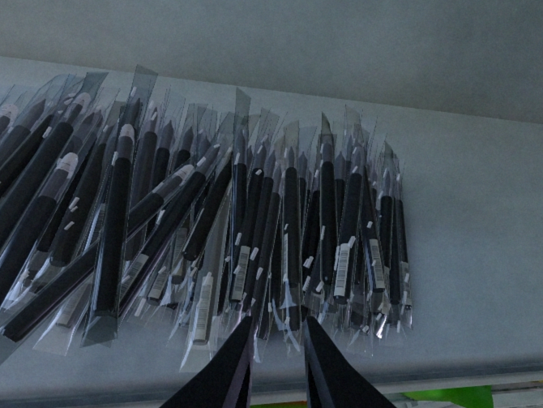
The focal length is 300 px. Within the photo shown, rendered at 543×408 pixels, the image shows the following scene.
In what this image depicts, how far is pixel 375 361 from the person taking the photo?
0.581 feet

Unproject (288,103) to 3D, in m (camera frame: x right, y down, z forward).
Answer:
(0.018, -0.104, 0.316)

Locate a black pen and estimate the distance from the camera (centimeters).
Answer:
[113,239], 14.6 centimeters

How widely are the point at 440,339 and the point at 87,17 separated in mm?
369

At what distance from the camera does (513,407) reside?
1019 millimetres

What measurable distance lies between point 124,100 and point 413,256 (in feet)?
0.91

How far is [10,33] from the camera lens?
275 millimetres

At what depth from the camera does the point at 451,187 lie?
27.8 cm

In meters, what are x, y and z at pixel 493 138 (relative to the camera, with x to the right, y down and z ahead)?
(0.257, -0.076, 0.342)

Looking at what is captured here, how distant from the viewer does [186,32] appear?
27.8 centimetres

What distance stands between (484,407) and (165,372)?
78.8cm

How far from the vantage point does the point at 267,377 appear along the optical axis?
16.4cm

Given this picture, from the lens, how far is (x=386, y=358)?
17.9cm

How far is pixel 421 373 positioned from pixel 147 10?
34.2cm

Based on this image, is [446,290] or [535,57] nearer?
[446,290]

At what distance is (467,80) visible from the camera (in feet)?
1.08

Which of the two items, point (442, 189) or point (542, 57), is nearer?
point (442, 189)

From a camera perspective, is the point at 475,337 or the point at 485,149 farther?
the point at 485,149
